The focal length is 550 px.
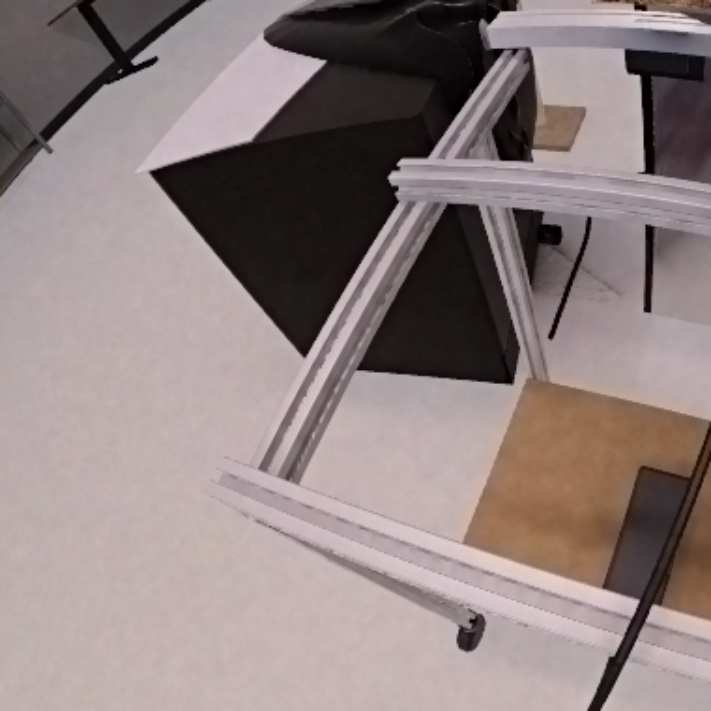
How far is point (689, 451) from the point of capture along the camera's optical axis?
0.499 metres

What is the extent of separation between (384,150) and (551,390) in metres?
0.329

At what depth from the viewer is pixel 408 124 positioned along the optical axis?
487mm

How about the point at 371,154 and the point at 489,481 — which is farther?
the point at 489,481

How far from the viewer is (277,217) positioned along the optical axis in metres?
0.676

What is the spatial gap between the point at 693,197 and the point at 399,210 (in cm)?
17.4

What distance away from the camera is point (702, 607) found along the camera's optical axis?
407 millimetres

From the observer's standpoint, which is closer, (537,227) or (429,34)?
(429,34)

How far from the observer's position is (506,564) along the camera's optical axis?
0.567 ft

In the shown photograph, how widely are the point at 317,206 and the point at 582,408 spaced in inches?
15.23

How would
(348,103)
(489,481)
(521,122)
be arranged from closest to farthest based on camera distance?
(348,103)
(489,481)
(521,122)

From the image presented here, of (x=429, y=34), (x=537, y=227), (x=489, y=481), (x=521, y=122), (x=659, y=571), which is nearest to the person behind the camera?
(x=659, y=571)

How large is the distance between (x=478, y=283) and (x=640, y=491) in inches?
12.42

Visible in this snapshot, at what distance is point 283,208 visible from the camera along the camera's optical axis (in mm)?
657

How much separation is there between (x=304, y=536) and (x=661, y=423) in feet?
1.565

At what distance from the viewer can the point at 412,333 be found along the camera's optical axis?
31.75 inches

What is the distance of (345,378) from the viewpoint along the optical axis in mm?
295

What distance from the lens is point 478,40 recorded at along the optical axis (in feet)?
1.604

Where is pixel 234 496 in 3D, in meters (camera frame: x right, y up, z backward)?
(-0.056, -0.062, -0.238)

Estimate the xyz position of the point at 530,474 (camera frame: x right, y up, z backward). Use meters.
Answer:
(0.190, -0.128, -0.564)

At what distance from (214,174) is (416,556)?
0.572 meters

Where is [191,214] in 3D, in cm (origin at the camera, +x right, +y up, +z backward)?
(-22.8, 19.8, -72.5)

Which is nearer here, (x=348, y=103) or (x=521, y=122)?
(x=348, y=103)
